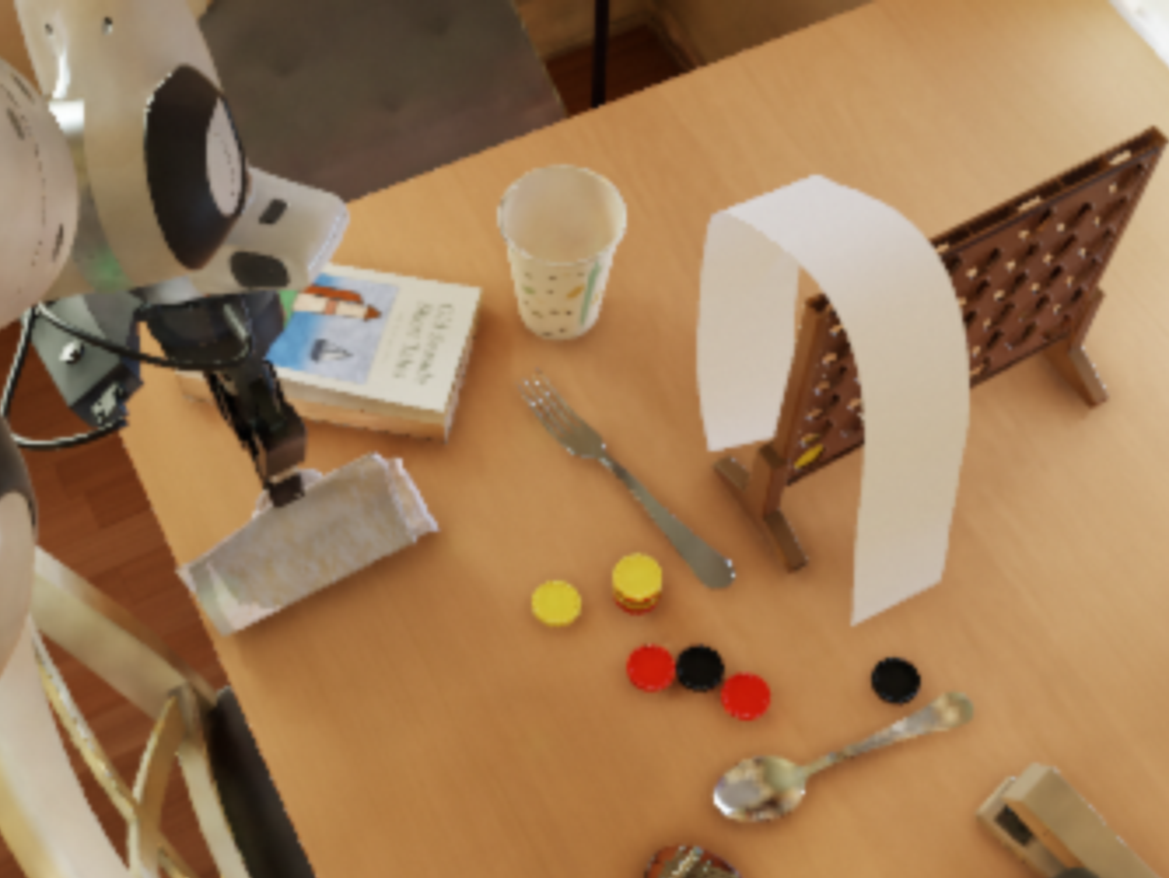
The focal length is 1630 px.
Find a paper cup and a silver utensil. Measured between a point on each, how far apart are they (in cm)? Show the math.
Paper cup: pixel (558, 208), depth ≈ 118.2 cm
Silver utensil: pixel (687, 547), depth ≈ 112.2 cm
Difference in the image plane ≈ 26.0 cm
Depth difference = 118.2 - 112.2 = 6.0 cm
Straight-line distance = √(difference in the image plane² + depth difference²) = √(26.0² + 6.0²) = 26.7 cm
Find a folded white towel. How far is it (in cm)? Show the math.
Location: (334, 508)
Opposite edges: (189, 590), (409, 478)
Size in pixels = √((409 - 189)² + (590 - 478)²) = 247 px
Physical size ≈ 16.0 cm
Distance = focal length · physical size / size in pixels = 1630 · 16.0 / 247 = 105.6 cm
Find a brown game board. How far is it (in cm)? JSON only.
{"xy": [981, 246], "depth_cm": 96.4}
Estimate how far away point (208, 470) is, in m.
1.159
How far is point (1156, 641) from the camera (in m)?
1.091
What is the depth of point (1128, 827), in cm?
102.9
